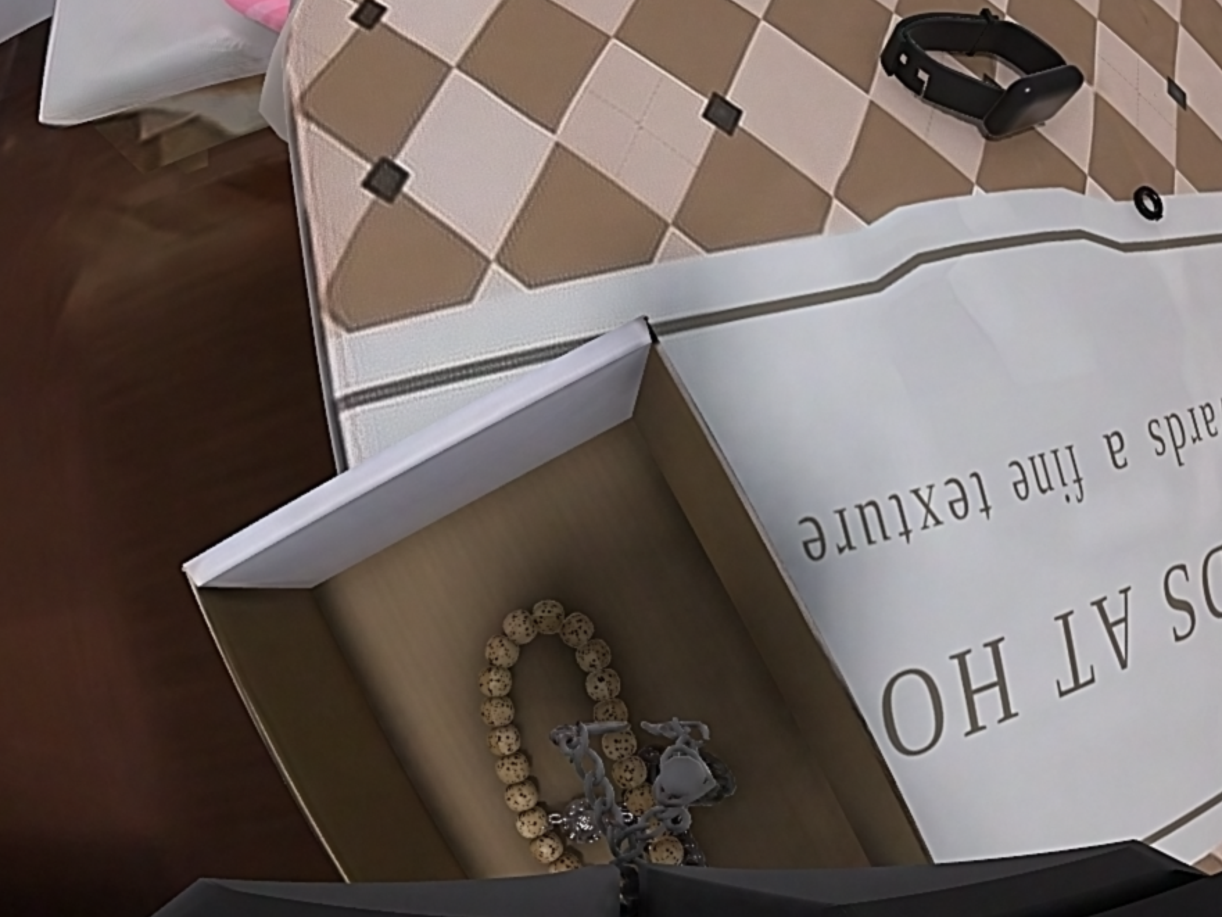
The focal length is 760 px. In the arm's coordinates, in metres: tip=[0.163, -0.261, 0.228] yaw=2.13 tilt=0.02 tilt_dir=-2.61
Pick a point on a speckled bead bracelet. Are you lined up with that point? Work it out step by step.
Speckled bead bracelet: pixel (602, 684)
Going straight down, the gripper lands at: (605, 727)
Gap right in the picture ≈ -0.001 m
Gap up in the picture ≈ 0.015 m
Picture right, in the arm's axes = (cos(yaw), sin(yaw)) = (cos(2.13), sin(2.13)) = (-0.531, 0.848)
Picture up, in the arm's axes = (-sin(yaw), cos(yaw)) = (-0.848, -0.531)
Move = gap right * picture right + gap up * picture up = -0.001 * (-0.531, 0.848) + 0.015 * (-0.848, -0.531) = (-0.012, -0.009) m
Goal = tip + move = (0.163, -0.261) + (-0.012, -0.009) = (0.151, -0.270) m
Length of the move = sqrt((-0.012)^2 + (-0.009)^2) = 0.015 m
Lined up (within 0.02 m)? 0.015 < 0.02, so yes
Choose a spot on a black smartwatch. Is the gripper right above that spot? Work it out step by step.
Black smartwatch: pixel (952, 85)
Going straight down, the gripper lands at: (605, 727)
Gap right in the picture ≈ 0.129 m
Gap up in the picture ≈ 0.219 m
Picture right, in the arm's axes = (cos(yaw), sin(yaw)) = (cos(2.13), sin(2.13)) = (-0.531, 0.848)
Picture up, in the arm's axes = (-sin(yaw), cos(yaw)) = (-0.848, -0.531)
Move = gap right * picture right + gap up * picture up = 0.129 * (-0.531, 0.848) + 0.219 * (-0.848, -0.531) = (-0.254, -0.007) m
Goal = tip + move = (0.163, -0.261) + (-0.254, -0.007) = (-0.091, -0.268) m
Length of the move = sqrt((-0.254)^2 + (-0.007)^2) = 0.254 m
Lined up (within 0.02 m)? 0.254 >= 0.02, so no
